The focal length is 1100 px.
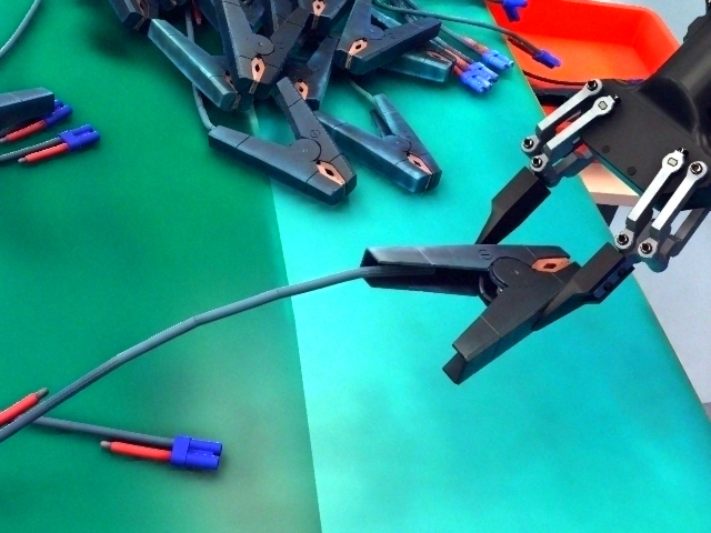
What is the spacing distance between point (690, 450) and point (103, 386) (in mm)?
396

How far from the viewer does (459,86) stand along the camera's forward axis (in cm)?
107.5

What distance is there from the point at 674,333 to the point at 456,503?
4.913ft

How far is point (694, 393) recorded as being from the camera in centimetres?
80.3

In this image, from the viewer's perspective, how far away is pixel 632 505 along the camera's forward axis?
2.322 ft

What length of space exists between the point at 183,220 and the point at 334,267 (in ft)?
0.391

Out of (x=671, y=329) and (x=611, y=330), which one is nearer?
(x=611, y=330)

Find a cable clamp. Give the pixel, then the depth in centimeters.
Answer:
(312,157), 88.0 centimeters

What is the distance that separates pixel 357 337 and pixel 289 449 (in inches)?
4.64

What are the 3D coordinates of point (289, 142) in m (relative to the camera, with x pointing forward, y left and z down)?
(0.939, 0.056, -0.105)

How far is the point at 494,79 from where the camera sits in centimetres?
108.1

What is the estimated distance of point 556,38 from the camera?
1.721 m

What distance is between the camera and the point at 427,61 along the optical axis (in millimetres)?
1047

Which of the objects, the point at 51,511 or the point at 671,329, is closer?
the point at 51,511

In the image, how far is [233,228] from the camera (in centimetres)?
83.6

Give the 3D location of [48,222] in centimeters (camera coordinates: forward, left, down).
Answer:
(79.6, 22.2, -3.2)

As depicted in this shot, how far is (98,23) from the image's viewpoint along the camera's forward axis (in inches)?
40.18
